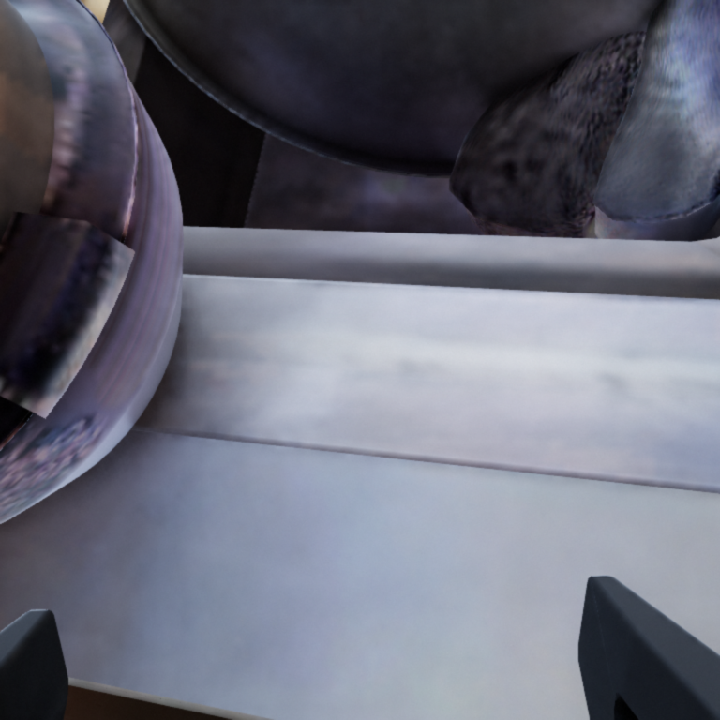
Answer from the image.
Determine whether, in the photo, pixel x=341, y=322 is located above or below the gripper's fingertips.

Above.

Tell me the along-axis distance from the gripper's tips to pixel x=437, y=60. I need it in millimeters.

189 mm.

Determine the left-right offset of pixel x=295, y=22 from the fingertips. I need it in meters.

Left 0.01 m.

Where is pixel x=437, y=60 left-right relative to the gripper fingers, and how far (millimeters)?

Right 32 mm.

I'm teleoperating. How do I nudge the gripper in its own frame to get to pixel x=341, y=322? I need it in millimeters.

Right 3 mm, down 14 mm and forward 126 mm.

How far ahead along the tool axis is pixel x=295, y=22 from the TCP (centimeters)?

19 cm.

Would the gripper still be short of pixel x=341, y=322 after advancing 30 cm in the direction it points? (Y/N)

N.

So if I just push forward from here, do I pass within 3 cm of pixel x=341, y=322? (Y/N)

Y.

